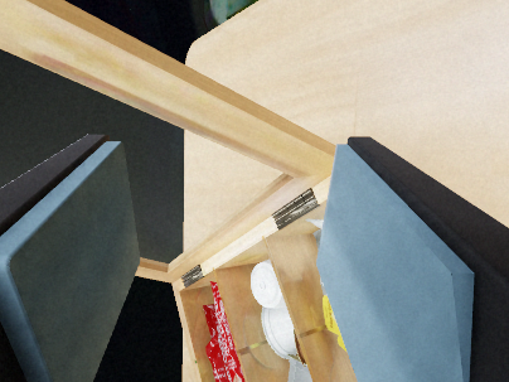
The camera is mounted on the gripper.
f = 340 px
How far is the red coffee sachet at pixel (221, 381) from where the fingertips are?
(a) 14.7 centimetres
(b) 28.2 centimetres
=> b
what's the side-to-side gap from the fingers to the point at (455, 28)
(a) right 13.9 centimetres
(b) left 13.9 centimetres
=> a
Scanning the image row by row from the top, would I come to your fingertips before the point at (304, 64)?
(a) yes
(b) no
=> b
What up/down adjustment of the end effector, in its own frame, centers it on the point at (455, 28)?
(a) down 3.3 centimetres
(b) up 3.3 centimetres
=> b
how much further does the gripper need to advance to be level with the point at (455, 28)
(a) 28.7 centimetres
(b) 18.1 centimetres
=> b
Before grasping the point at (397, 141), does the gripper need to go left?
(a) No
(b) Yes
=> a
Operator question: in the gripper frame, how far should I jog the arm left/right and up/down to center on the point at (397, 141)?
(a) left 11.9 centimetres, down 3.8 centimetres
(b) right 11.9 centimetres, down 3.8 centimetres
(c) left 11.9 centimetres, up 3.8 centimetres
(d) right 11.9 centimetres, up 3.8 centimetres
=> b
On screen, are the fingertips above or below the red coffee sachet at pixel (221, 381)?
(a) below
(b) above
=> b
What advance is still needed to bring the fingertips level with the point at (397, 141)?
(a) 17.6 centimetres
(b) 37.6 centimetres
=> a
